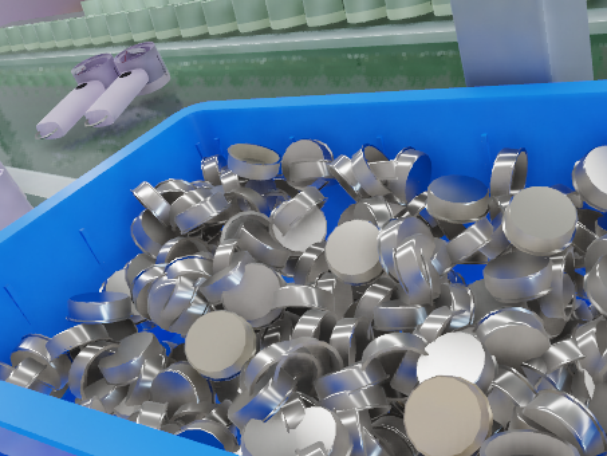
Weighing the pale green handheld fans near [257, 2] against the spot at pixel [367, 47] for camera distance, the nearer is the spot at pixel [367, 47].
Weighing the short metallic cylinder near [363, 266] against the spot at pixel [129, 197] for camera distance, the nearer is the short metallic cylinder near [363, 266].
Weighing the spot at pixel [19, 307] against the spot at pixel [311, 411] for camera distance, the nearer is the spot at pixel [311, 411].
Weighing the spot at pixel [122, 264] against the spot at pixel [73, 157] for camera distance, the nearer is the spot at pixel [122, 264].
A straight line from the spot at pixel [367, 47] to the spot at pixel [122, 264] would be 661 millimeters long.
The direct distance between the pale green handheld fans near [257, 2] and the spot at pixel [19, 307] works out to 915 millimeters.
